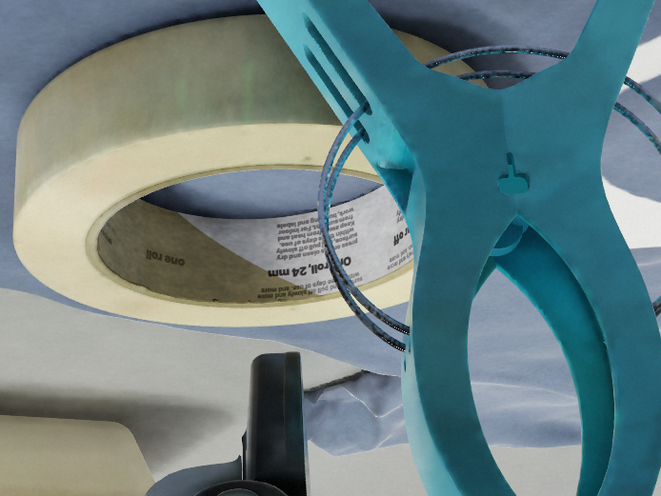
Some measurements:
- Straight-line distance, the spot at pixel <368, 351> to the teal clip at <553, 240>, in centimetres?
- 25.0 centimetres
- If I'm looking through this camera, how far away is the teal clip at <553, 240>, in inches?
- 6.5 inches
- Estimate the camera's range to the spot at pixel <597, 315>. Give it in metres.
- 0.161 metres
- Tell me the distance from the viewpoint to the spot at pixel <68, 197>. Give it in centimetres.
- 23.4 centimetres
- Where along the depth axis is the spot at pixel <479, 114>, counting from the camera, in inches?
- 6.8 inches
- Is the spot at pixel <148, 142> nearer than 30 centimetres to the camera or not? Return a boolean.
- True
